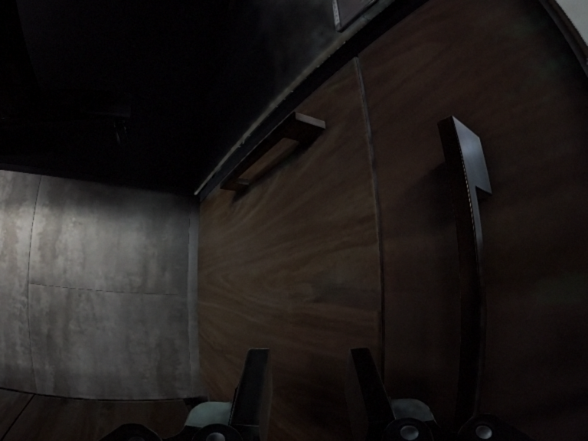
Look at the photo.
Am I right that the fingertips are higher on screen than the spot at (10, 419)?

yes

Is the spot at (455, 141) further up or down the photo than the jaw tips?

up

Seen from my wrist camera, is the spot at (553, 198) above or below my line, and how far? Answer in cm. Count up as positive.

6.4

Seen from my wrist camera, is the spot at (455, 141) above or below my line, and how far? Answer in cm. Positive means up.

8.6

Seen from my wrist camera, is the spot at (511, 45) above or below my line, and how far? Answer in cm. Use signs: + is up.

15.0

